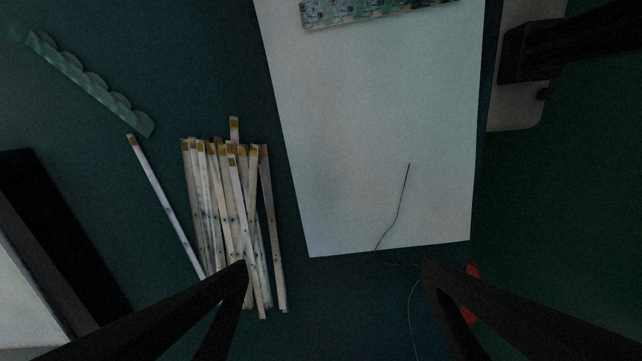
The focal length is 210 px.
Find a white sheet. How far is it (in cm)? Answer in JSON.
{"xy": [370, 69], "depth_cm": 20.5}
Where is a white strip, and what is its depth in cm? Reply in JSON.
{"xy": [234, 179], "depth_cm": 23.4}
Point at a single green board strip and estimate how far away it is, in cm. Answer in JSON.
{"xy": [73, 62], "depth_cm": 20.9}
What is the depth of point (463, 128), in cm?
22.0
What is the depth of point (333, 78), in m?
0.208
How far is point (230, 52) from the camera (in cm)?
20.5
